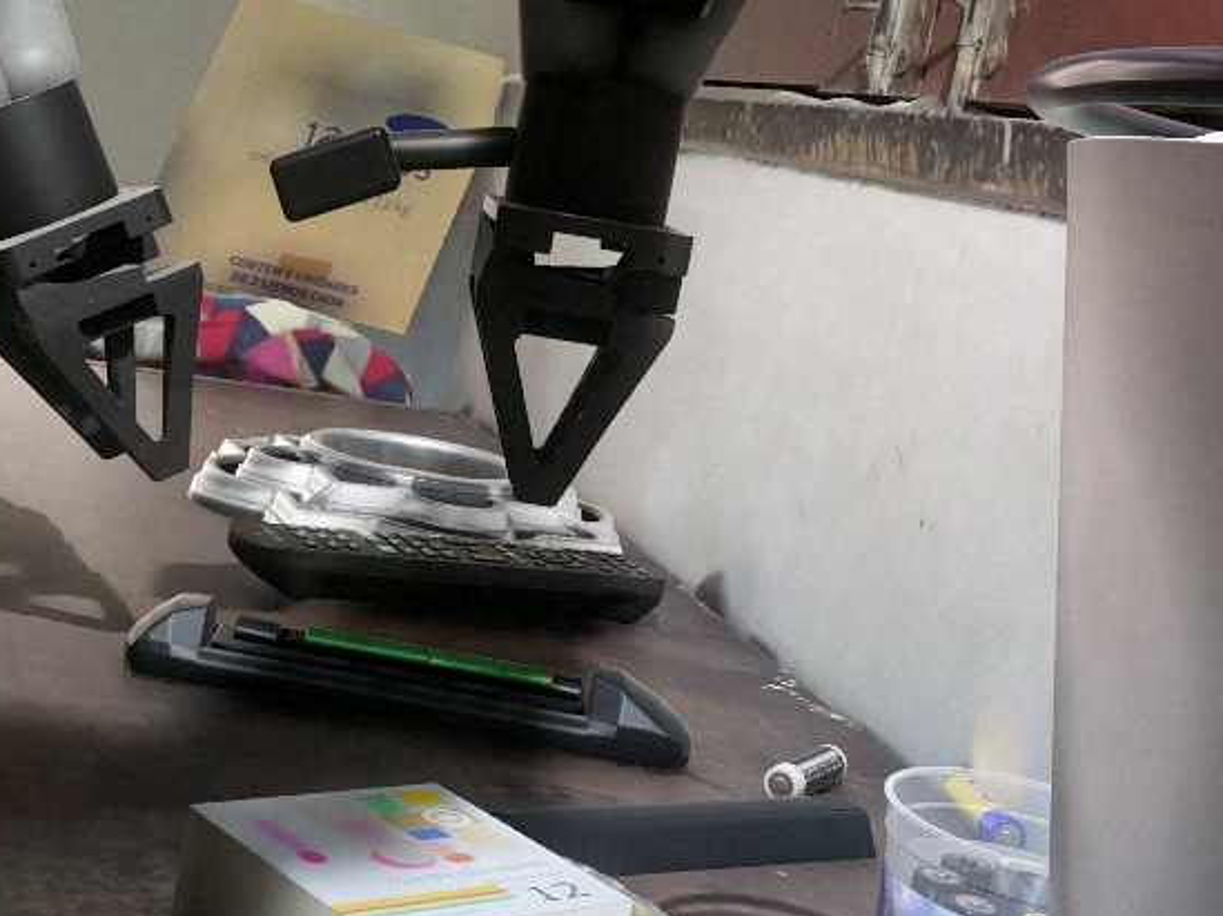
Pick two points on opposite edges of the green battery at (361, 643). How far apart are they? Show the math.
Physical size ≈ 4.9 cm
Edges: (305, 633), (429, 656)
Apparent size = √((429 - 305)² + (656 - 633)²) = 126 px
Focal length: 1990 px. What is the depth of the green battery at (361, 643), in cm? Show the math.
Distance from the camera = focal length · physical size / apparent size = 1990 · 4.9 / 126 = 77.4 cm
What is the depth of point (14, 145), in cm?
71.4
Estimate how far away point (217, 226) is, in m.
1.569
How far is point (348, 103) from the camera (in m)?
1.606
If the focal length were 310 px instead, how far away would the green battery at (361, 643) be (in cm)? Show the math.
Distance from the camera = focal length · physical size / apparent size = 310 · 4.9 / 126 = 12.1 cm
